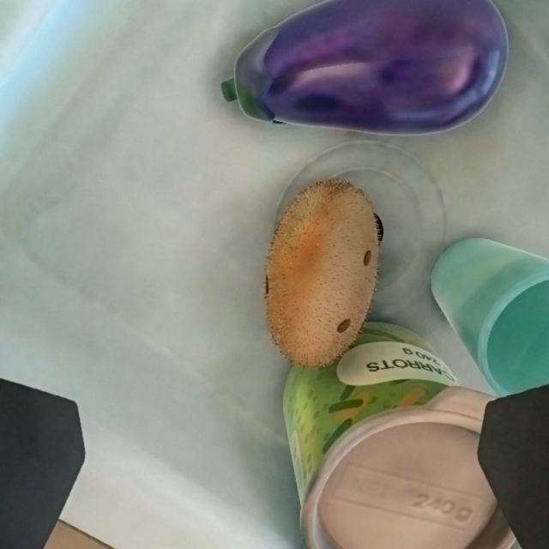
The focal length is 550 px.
Query: How distant is the purple eggplant from the gripper fingertips? Reply in plain English.
Result: Distance from the claw tips to the purple eggplant is estimated at 92 mm.
Query: How distant is the surface at (364, 180) from the gripper fingertips? Reply in plain English.
Result: Distance from the claw tips to the surface at (364, 180) is estimated at 115 mm.
Query: How distant is the surface at (129, 473) from the gripper fingertips? Reply in plain English.
Result: Distance from the claw tips to the surface at (129, 473) is estimated at 72 mm.
Query: How distant is the surface at (358, 470) from the gripper fingertips? Reply in plain English.
Result: Distance from the claw tips to the surface at (358, 470) is estimated at 73 mm.
